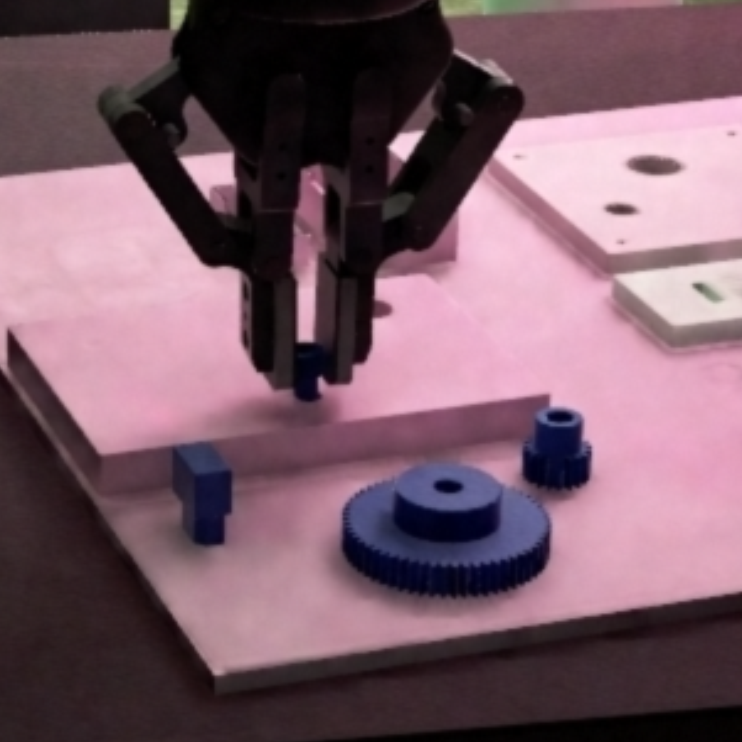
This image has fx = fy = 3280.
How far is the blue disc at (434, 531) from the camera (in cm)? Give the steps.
True size ≈ 6.0 cm
Edge pixels: (343, 531), (551, 531)
Size in the image = 551 − 343 = 208 px
Depth = focal length × true size / size in the image = 3280 × 6.0 / 208 = 94.6 cm
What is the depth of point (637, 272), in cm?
113.9
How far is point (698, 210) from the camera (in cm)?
119.4
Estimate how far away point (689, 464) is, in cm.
101.5
